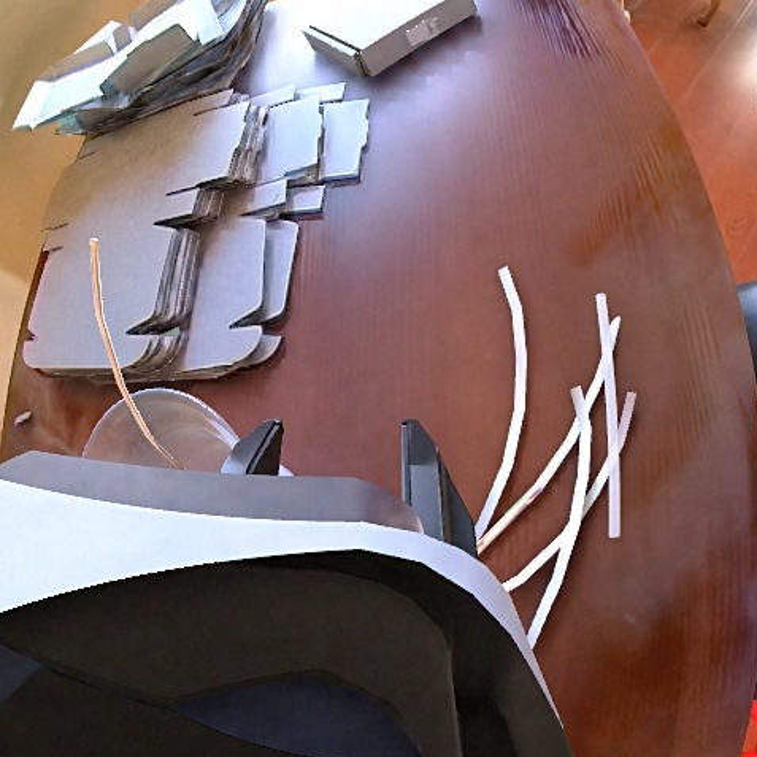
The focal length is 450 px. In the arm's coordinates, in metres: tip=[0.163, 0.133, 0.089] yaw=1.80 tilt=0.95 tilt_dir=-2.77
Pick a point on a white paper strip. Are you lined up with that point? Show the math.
White paper strip: at (514, 432)
Where the gripper would land if lowered straight down: (408, 446)
Offset right in the picture ≈ 0.055 m
Offset up in the picture ≈ 0.005 m
Picture right, in the arm's axes = (cos(yaw), sin(yaw)) = (cos(1.80), sin(1.80)) = (-0.227, 0.974)
Picture up, in the arm's axes = (-sin(yaw), cos(yaw)) = (-0.974, -0.227)
Move = offset right · picture right + offset up · picture up = 0.055 · (-0.227, 0.974) + 0.005 · (-0.974, -0.227) = (-0.017, 0.052) m
Target = tip + move = (0.163, 0.133) + (-0.017, 0.052) = (0.146, 0.185) m
Distance to move = √((-0.017)² + 0.052²) = 0.055 m
Lined up (within 0.02 m)? 0.055 ≥ 0.02, so no
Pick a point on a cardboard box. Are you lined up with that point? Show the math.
Cardboard box: at (357, 26)
Where the gripper would land if lowered straight down: (408, 446)
Offset right in the picture ≈ -0.037 m
Offset up in the picture ≈ 0.321 m
Picture right, in the arm's axes = (cos(yaw), sin(yaw)) = (cos(1.80), sin(1.80)) = (-0.227, 0.974)
Picture up, in the arm's axes = (-sin(yaw), cos(yaw)) = (-0.974, -0.227)
Move = offset right · picture right + offset up · picture up = -0.037 · (-0.227, 0.974) + 0.321 · (-0.974, -0.227) = (-0.304, -0.109) m
Target = tip + move = (0.163, 0.133) + (-0.304, -0.109) = (-0.141, 0.024) m
Distance to move = √((-0.304)² + (-0.109)²) = 0.323 m
Lined up (within 0.02 m)? 0.323 ≥ 0.02, so no
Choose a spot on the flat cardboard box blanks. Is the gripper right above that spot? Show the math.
Flat cardboard box blanks: at (124, 162)
Where the gripper would land if lowered straight down: (408, 446)
Offset right in the picture ≈ -0.243 m
Offset up in the picture ≈ 0.219 m
Picture right, in the arm's axes = (cos(yaw), sin(yaw)) = (cos(1.80), sin(1.80)) = (-0.227, 0.974)
Picture up, in the arm's axes = (-sin(yaw), cos(yaw)) = (-0.974, -0.227)
Move = offset right · picture right + offset up · picture up = -0.243 · (-0.227, 0.974) + 0.219 · (-0.974, -0.227) = (-0.158, -0.286) m
Target = tip + move = (0.163, 0.133) + (-0.158, -0.286) = (0.005, -0.153) m
Distance to move = √((-0.158)² + (-0.286)²) = 0.327 m
Lined up (within 0.02 m)? 0.327 ≥ 0.02, so no
